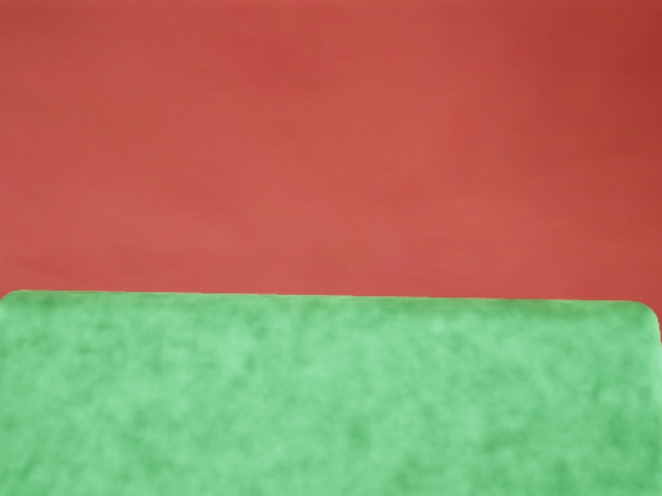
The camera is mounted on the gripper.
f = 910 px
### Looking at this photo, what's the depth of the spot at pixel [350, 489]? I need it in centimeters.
About 7.1 centimeters.

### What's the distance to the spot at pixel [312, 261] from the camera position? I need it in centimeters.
About 20.5 centimeters.

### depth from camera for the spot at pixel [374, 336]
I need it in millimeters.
About 76 millimeters.

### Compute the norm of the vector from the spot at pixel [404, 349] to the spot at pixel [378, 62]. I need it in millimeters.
About 86 millimeters.

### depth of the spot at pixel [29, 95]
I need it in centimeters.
About 16.0 centimeters.

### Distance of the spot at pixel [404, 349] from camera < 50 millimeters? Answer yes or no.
No.

